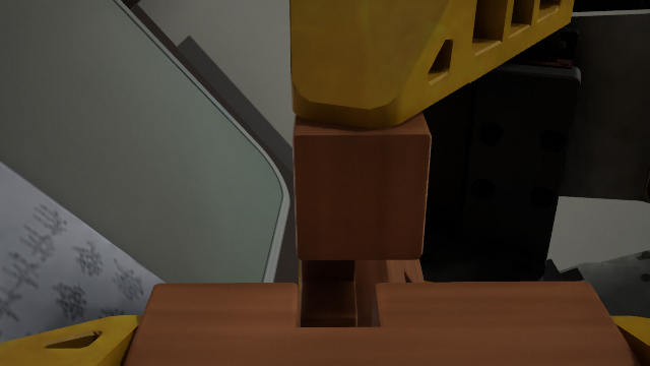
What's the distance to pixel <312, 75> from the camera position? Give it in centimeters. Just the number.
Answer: 8.6
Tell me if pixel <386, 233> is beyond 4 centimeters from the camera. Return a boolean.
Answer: True
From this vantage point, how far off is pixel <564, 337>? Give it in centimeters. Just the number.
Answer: 7.8
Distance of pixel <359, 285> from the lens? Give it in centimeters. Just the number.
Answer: 10.7
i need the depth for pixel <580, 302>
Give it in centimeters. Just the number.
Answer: 8.4
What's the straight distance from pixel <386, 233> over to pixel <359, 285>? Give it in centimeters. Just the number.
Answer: 2.0
